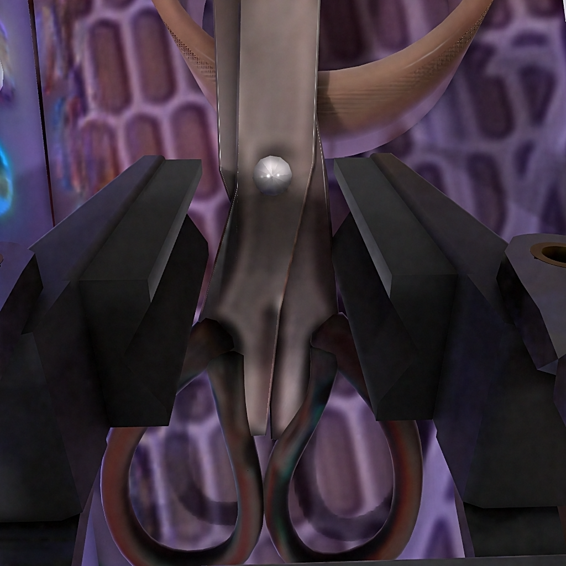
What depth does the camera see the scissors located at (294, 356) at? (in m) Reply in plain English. I'd estimate 0.116 m.
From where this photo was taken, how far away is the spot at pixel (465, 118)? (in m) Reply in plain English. It's about 0.151 m away.
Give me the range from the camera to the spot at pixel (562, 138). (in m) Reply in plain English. Roughly 0.148 m.
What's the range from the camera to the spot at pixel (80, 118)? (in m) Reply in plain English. I'd estimate 0.162 m.
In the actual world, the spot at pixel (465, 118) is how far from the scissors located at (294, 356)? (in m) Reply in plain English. I'd say 0.092 m.
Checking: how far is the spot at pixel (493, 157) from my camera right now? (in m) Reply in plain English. Depth: 0.150 m.
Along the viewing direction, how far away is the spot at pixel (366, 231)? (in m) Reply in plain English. Around 0.070 m.
